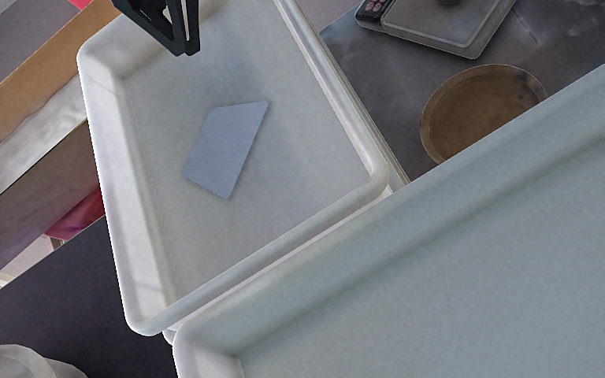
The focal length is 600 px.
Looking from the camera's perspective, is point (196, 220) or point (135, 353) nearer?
point (196, 220)

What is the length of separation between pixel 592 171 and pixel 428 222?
0.472 feet

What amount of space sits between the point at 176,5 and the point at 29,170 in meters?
1.00

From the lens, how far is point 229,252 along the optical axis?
0.66m

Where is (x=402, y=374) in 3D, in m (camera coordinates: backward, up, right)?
(-0.513, -0.159, 0.086)

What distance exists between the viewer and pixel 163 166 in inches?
30.19

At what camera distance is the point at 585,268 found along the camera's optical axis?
481 mm

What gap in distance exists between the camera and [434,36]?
2.703 ft

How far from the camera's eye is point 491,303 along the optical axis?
504 millimetres

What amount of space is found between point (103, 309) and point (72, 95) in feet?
3.32

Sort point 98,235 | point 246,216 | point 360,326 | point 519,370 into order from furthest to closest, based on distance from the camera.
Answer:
1. point 98,235
2. point 246,216
3. point 360,326
4. point 519,370

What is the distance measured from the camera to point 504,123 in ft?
2.36

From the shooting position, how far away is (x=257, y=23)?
0.80 metres

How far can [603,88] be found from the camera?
1.542ft

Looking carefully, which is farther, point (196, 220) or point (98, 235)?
point (98, 235)

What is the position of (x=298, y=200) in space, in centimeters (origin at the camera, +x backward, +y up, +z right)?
(-64.6, -1.2, -0.5)

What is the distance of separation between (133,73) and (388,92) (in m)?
0.38

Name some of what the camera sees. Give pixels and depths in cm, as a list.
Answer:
- dough scraper (207,166): 72.6 cm
- brown bowl (429,150): 73.3 cm
